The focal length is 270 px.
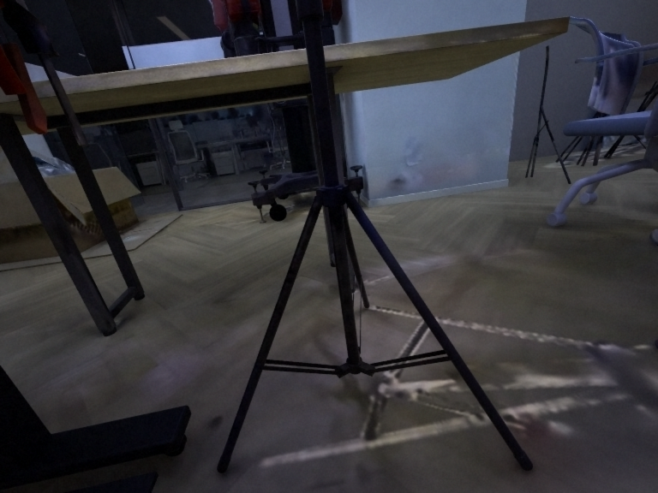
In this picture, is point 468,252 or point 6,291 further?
point 6,291

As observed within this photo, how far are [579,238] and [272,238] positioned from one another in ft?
4.718

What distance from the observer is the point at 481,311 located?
770 mm

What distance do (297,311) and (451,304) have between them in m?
0.478

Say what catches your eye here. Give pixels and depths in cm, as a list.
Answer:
- office chair (620, 53): 91.8 cm
- black tripod stand (334, 198): 41.3 cm

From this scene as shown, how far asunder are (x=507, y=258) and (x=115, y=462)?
1.218 m

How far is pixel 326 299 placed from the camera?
0.929 meters

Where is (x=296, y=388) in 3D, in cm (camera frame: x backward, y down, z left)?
(-61.4, 31.9, 7.2)

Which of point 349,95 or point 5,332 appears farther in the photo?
point 349,95

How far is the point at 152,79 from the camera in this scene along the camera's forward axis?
0.580 metres

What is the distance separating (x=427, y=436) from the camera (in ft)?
1.586

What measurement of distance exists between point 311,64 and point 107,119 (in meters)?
0.750

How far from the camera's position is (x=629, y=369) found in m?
0.552

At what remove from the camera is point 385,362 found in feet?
1.706

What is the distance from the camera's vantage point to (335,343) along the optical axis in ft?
2.391

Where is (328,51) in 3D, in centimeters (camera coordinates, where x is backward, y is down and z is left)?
(-59.8, -42.7, 0.1)

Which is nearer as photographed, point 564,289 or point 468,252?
point 564,289

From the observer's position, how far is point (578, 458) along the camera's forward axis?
42.6cm
